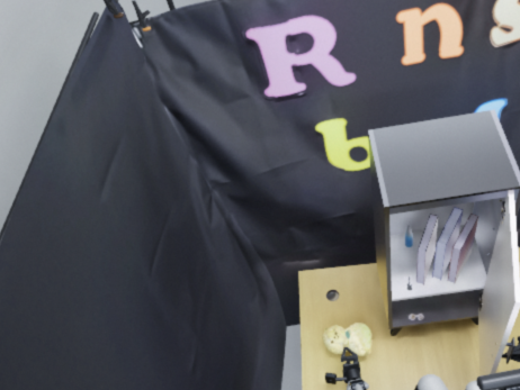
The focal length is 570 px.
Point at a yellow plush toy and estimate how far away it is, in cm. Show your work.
Location: (338, 337)
Opposite edges: (322, 339), (371, 339)
Size in the image = 371 − 322 = 49 px
Physical size ≈ 20.4 cm
Depth = focal length × physical size / size in the image = 570 × 20.4 / 49 = 237.3 cm
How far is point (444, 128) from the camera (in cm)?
176.4
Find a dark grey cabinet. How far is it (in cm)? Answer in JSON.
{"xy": [402, 175], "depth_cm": 168.3}
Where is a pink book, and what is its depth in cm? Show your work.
Location: (466, 241)
Opposite edges: (447, 277), (478, 217)
Size in the image = √((478 − 447)² + (277 − 217)²) = 68 px
Physical size ≈ 25.8 cm
Depth = focal length × physical size / size in the image = 570 × 25.8 / 68 = 216.3 cm
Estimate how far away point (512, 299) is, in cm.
147.9
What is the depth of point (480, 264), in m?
2.161
